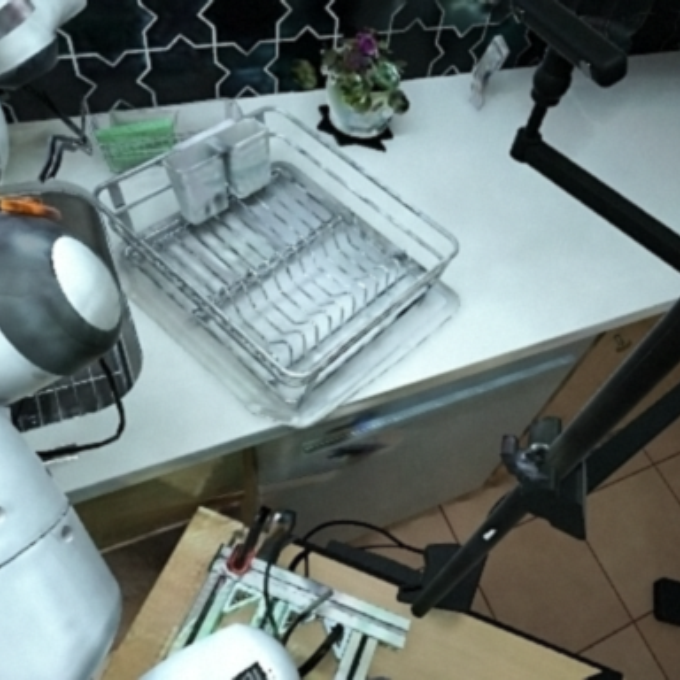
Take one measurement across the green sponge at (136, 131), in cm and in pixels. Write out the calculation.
True size ≈ 10.8 cm
Edges: (97, 138), (173, 125)
Size in pixels = √((173 − 97)² + (138 − 125)²) = 77 px
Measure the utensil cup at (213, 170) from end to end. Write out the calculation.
True size ≈ 15.7 cm
Edges: (173, 191), (268, 143)
Size in pixels = √((268 − 173)² + (191 − 143)²) = 106 px
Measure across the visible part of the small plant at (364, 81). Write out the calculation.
True size ≈ 17.8 cm
Edges: (362, 28), (367, 137)
Size in pixels = √((367 − 362)² + (137 − 28)²) = 109 px
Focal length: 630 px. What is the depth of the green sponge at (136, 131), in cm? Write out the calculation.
Depth = focal length × true size ÷ size in pixels = 630 × 10.8 ÷ 77 = 88.4 cm
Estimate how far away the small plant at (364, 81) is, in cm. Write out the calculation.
Depth = focal length × true size ÷ size in pixels = 630 × 17.8 ÷ 109 = 102.9 cm
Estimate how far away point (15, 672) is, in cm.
34.4
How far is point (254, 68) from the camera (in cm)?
109.4
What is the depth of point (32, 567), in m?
0.354
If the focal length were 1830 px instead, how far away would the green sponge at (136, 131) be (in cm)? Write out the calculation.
Depth = focal length × true size ÷ size in pixels = 1830 × 10.8 ÷ 77 = 256.7 cm
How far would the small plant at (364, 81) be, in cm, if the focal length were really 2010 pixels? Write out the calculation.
Depth = focal length × true size ÷ size in pixels = 2010 × 17.8 ÷ 109 = 328.2 cm
